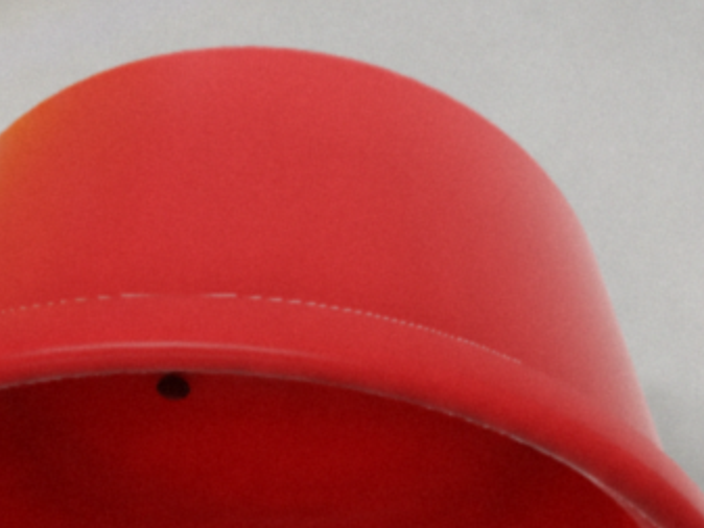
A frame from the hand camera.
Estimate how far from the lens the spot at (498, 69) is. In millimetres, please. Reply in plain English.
About 194 millimetres.
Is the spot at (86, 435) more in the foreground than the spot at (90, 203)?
Nope
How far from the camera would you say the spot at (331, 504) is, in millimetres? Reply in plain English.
It's about 133 millimetres away.
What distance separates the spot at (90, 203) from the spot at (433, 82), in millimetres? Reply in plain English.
They're about 114 millimetres apart.
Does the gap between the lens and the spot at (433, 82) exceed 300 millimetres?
Nope
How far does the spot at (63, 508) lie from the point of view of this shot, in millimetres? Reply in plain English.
Around 128 millimetres.
